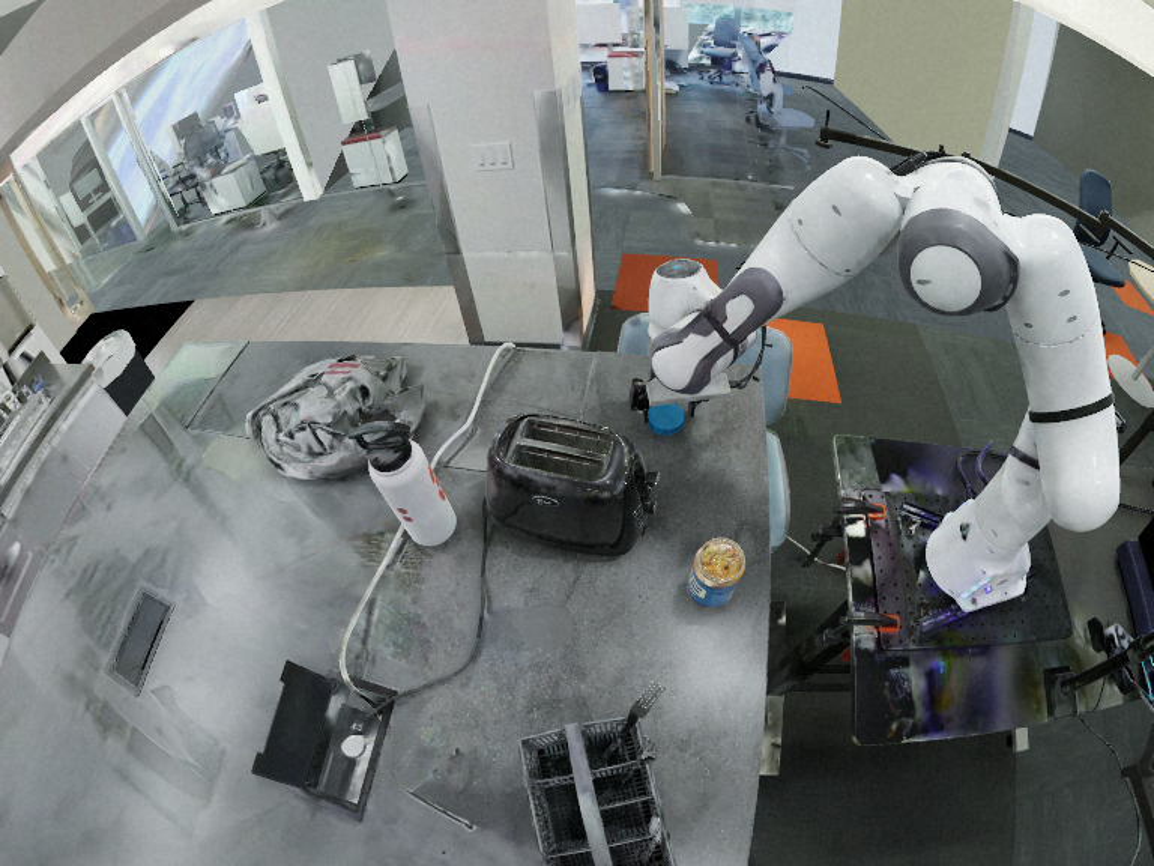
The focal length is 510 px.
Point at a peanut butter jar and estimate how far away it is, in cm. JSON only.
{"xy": [708, 572], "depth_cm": 69.1}
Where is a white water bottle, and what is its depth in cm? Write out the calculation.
Pixel: (416, 499)
Endpoints: (393, 512), (438, 482)
Span in the image = sqrt((438 - 393)^2 + (512 - 482)^2) = 54 px
True span: about 8.8 cm
Distance from the camera = focal length * true span / span in the image = 510 * 8.8 / 54 = 83.1 cm
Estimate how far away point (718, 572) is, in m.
0.69
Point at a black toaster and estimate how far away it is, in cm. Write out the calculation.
Pixel: (556, 456)
Endpoints: (485, 467), (656, 502)
Span in the image = sqrt((656 - 485)^2 + (502 - 467)^2) = 175 px
True span: about 27.7 cm
Distance from the camera = focal length * true span / span in the image = 510 * 27.7 / 175 = 80.7 cm
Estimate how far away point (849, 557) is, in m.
0.78
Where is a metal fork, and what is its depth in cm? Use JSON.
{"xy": [639, 710], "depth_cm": 55.1}
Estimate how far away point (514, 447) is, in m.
0.77
